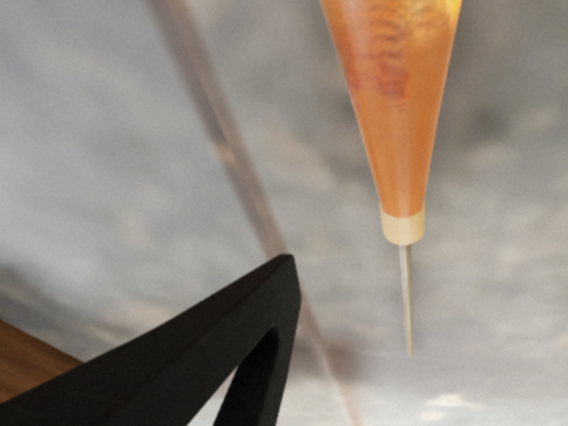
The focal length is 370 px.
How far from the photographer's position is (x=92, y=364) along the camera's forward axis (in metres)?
0.049

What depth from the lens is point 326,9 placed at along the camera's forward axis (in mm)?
76

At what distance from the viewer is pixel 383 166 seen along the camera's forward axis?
0.102m

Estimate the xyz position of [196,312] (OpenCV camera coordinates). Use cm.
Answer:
(-1.0, 1.4, 5.9)

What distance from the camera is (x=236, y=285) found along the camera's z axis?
6.7 centimetres

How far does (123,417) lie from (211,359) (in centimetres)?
1.4

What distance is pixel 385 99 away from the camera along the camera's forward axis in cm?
8.2

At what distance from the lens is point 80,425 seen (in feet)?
0.129

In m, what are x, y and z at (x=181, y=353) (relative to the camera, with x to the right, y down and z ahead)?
(-0.009, 0.016, 0.049)

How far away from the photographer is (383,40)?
0.071 metres

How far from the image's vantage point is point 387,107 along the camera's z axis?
8.4 centimetres

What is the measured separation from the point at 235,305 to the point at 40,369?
0.261 m

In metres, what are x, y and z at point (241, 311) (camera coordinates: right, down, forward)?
(-0.004, 0.015, 0.061)

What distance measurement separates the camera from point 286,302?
80 mm
